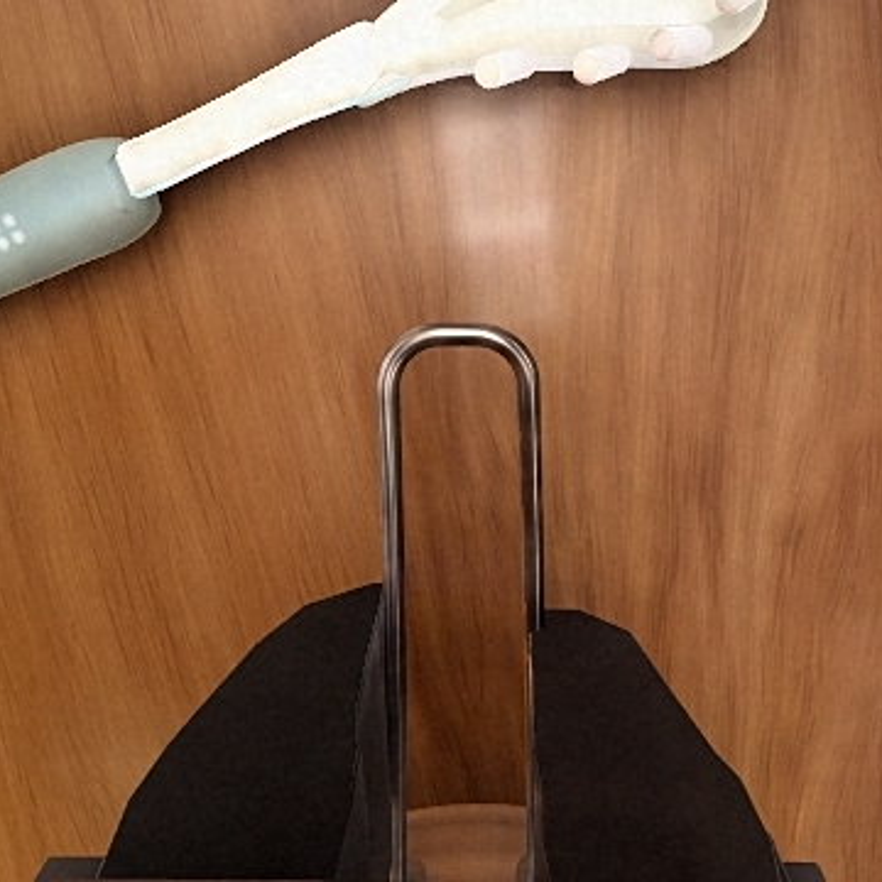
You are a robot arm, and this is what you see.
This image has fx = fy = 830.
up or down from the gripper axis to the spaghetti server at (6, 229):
up
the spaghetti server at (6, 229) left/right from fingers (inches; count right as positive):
-2.6
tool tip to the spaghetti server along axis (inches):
1.4
